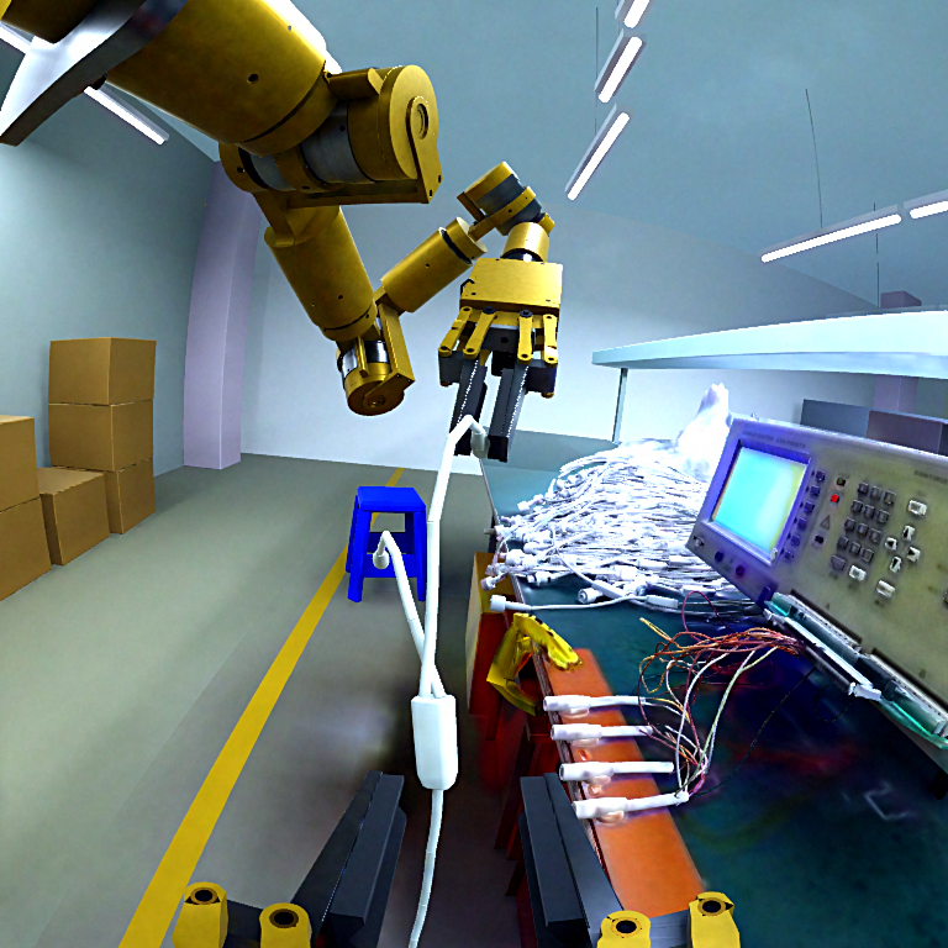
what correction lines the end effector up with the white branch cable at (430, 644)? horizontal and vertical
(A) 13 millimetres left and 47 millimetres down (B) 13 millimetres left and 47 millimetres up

(B)

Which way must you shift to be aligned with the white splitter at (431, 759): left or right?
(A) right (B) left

(B)

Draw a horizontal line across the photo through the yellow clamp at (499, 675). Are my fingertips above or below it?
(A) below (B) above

(A)

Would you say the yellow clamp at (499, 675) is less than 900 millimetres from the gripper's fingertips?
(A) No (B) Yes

(B)

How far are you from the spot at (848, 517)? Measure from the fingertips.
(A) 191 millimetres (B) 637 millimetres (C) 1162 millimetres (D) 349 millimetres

(D)

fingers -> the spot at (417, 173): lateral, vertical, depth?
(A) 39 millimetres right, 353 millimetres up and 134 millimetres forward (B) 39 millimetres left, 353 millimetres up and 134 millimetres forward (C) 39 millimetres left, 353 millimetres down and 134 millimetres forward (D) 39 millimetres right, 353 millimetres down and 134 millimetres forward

(B)

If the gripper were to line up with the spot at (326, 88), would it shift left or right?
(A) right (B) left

(B)

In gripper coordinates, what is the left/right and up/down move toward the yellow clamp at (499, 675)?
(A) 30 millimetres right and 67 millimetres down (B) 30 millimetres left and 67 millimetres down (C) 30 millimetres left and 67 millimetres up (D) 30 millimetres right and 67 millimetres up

(A)

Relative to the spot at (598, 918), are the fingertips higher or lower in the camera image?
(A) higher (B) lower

(A)

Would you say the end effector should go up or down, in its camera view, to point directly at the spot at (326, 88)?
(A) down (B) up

(B)

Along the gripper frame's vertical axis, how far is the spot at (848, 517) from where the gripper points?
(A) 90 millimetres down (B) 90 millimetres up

(B)

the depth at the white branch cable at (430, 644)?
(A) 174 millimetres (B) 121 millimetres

(A)

